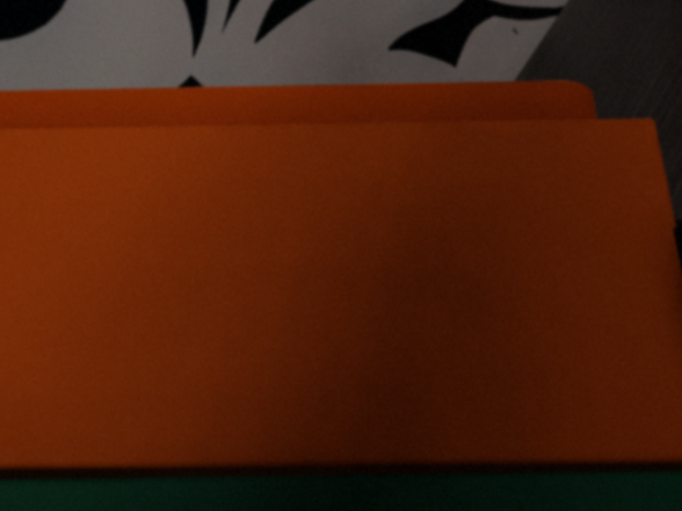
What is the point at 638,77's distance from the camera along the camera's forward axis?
51.4 cm

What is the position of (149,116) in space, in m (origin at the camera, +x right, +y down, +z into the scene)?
(-0.017, -0.012, 0.074)

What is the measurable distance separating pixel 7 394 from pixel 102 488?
0.033 ft

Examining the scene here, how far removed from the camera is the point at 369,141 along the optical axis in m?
0.069

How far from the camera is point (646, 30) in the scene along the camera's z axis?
0.549m

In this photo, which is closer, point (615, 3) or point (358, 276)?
point (358, 276)

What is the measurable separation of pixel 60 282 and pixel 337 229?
0.071ft

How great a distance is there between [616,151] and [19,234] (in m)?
0.048

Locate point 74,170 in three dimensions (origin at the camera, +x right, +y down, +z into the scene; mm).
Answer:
(-22, -7, 68)

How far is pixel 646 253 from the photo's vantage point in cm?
6.5

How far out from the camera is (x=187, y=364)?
6.1 cm

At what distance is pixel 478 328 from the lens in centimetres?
6.2

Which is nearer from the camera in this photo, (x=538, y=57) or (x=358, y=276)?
(x=358, y=276)

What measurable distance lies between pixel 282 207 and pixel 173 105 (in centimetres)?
1.6

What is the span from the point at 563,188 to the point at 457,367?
0.057 feet

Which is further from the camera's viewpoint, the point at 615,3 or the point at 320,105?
the point at 615,3

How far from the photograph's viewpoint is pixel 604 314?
0.206 feet

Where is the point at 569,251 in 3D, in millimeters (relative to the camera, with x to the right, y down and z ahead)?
(18, 0, 65)

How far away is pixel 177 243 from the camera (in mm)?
65

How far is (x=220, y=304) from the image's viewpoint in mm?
63

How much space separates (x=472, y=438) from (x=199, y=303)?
2.2cm
